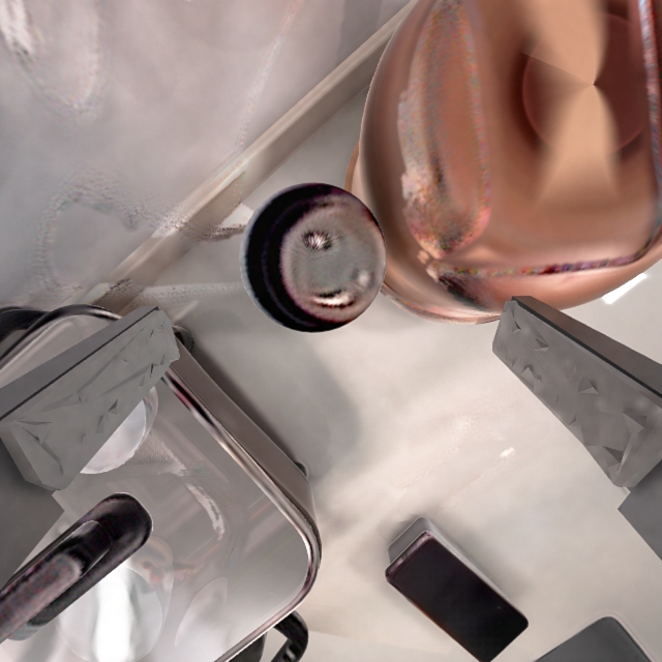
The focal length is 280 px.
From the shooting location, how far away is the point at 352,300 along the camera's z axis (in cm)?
11.6

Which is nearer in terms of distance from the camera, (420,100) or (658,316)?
(420,100)

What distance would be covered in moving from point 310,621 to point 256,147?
58.0cm

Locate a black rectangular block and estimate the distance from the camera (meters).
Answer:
(434, 582), 0.318 meters

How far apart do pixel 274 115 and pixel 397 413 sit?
0.351m

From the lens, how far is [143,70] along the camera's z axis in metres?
0.169

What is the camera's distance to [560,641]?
358 mm

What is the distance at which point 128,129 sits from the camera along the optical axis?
0.628ft

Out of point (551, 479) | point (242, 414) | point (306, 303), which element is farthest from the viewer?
point (551, 479)

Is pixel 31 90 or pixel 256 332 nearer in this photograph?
pixel 31 90

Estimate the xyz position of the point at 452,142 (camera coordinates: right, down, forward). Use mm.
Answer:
(59, -92, 136)

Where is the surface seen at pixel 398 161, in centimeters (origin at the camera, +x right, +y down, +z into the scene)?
(3.7, -9.1, 15.0)

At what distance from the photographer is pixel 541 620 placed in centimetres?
35.7

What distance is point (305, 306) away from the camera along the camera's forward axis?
117 mm

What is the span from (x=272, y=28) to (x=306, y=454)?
1.334 ft

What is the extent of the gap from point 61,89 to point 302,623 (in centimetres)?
42.1

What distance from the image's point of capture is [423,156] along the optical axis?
5.55 inches

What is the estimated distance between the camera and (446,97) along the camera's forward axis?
0.134 meters
